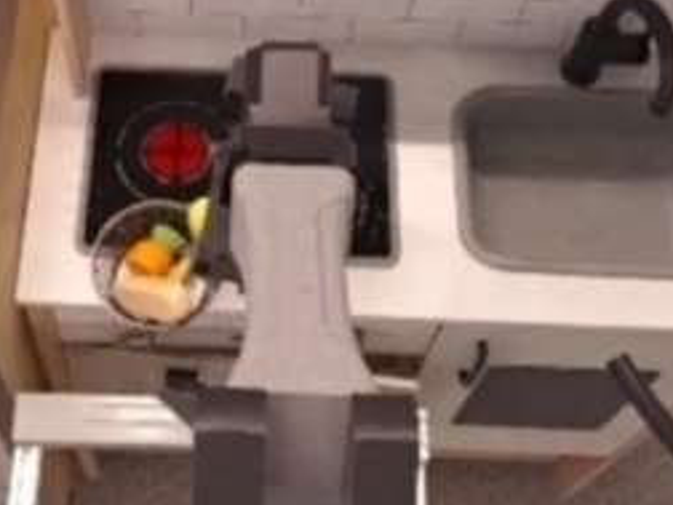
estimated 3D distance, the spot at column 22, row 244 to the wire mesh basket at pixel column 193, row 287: 0.154 m
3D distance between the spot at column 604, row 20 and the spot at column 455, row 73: 0.142 m
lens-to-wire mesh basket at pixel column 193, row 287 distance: 0.962 m
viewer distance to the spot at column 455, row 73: 1.080 m
